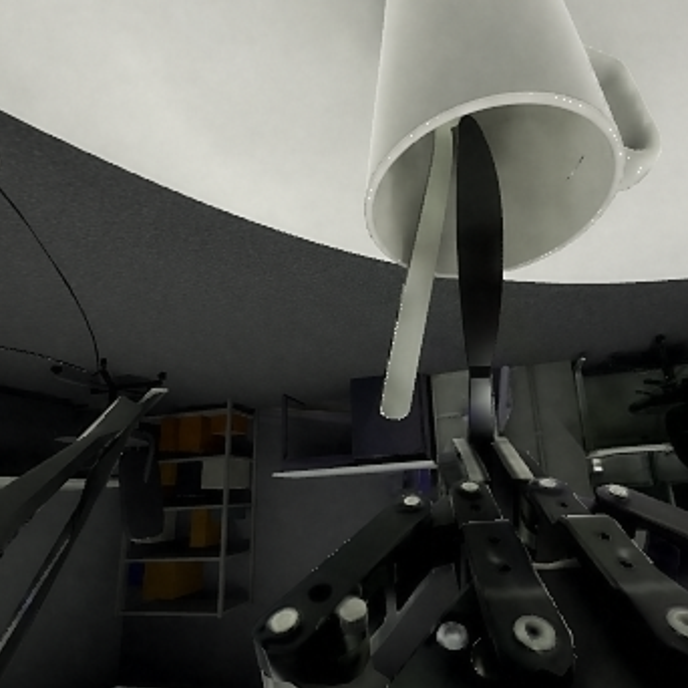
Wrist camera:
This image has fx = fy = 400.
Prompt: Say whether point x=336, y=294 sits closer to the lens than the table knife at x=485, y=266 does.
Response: nope

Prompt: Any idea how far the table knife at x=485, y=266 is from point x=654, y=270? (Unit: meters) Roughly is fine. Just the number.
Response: 0.35

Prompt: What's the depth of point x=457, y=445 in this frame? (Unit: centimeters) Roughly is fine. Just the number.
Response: 14

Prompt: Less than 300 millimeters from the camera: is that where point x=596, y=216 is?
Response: yep

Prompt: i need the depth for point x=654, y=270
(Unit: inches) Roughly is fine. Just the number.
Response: 15

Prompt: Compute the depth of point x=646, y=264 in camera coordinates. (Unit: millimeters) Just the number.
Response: 366

